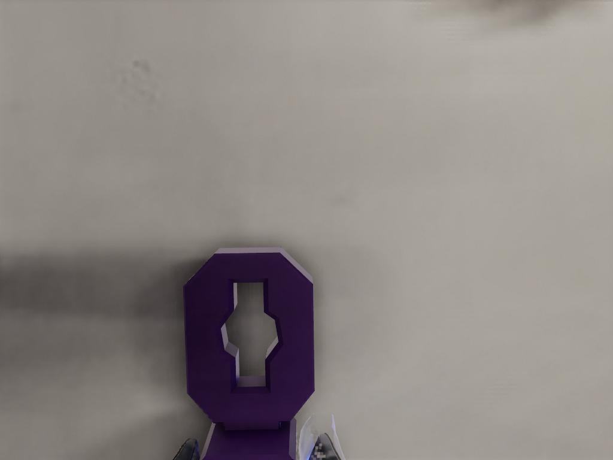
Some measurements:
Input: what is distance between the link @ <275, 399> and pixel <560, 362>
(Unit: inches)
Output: 2.4
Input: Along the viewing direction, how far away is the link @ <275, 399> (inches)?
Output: 4.0
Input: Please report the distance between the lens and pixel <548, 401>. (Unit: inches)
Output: 5.2
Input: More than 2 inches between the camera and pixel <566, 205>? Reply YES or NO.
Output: YES.
